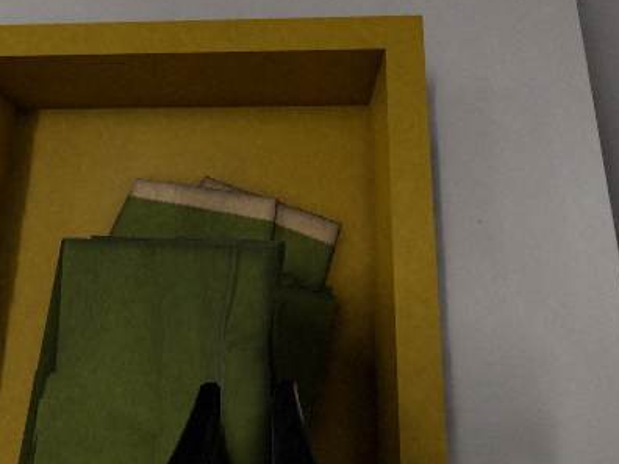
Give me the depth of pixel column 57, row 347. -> 21.1cm
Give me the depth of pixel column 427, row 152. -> 24.5cm
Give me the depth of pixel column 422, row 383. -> 21.4cm
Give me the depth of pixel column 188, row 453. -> 9.0cm
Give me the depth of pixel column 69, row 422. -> 19.6cm
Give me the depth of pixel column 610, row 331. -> 28.8cm
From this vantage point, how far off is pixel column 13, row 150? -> 30.5cm
